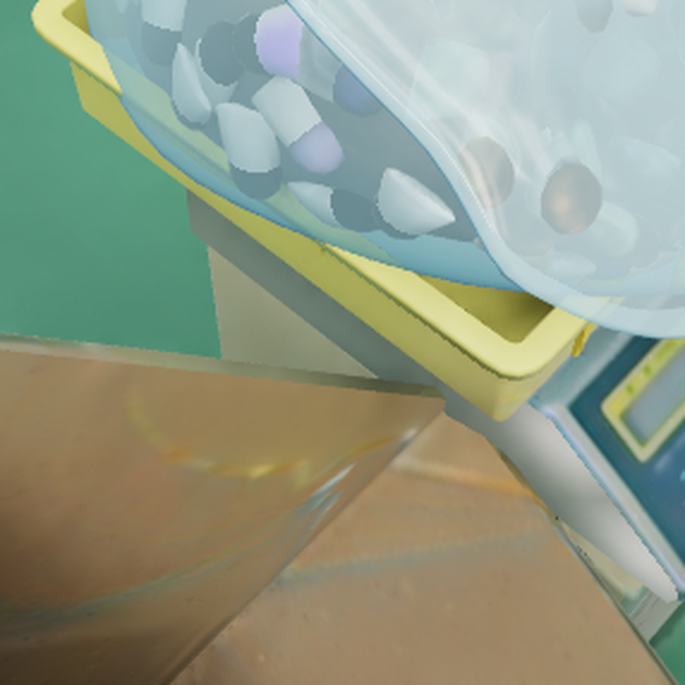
> Is distance camera to the point at 444,437 smaller than 100cm? Return JSON.
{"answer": true}
> What's the camera depth reading for the point at 635,415, in centimetres? No need to be exact. Return JSON.
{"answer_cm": 57}
> What distance separates the point at 595,609 from the camera, in centimetres? No need to be exact. Return JSON.
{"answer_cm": 57}
> The point at 566,576 nearer to the lens than the point at 3,125? Return JSON.
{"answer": true}
> So how far is the point at 3,125 from the point at 635,415, in centimetres? No need to be exact. Return JSON.
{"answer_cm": 82}
